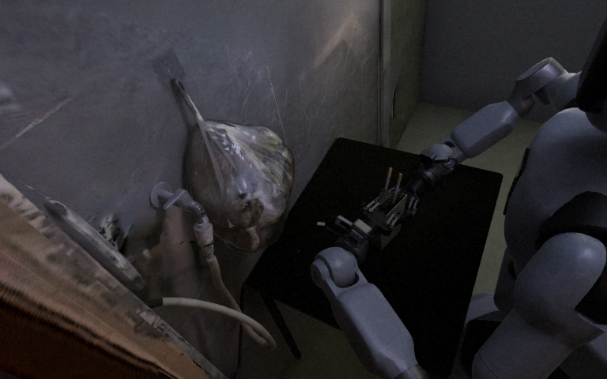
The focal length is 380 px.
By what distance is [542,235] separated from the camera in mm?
585

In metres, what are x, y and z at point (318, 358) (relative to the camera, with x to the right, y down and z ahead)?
(0.068, 0.746, 1.676)

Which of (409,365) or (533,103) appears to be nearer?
(409,365)

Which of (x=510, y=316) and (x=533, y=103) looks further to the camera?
(x=533, y=103)

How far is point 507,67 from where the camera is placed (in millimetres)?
2234

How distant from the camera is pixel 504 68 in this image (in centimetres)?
224.3

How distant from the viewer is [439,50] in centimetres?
235.1

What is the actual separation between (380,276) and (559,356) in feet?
1.857

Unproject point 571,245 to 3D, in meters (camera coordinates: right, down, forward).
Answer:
(0.367, 0.077, 0.521)

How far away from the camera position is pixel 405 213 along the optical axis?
1.106 metres

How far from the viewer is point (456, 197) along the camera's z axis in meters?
1.220

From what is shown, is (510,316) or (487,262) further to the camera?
(487,262)

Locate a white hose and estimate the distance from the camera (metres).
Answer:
(175, 302), 0.756 metres

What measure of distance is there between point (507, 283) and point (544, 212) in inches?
15.07

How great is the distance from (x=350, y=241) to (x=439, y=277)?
1.200ft

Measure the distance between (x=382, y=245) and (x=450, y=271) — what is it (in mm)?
197

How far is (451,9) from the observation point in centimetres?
214.4

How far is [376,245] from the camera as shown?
1.132m
